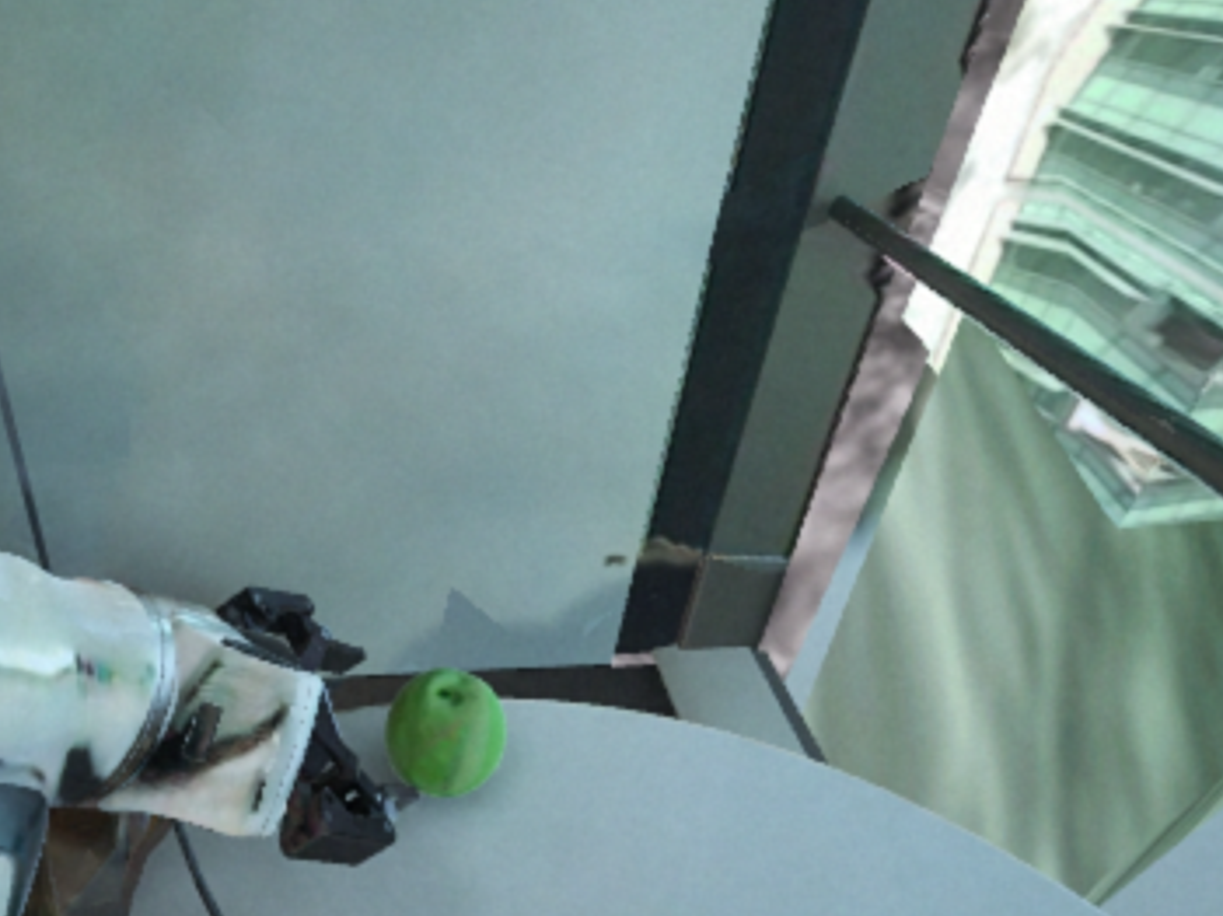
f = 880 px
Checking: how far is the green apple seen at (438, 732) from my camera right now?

About 54.6cm.

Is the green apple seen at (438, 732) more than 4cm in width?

Yes.

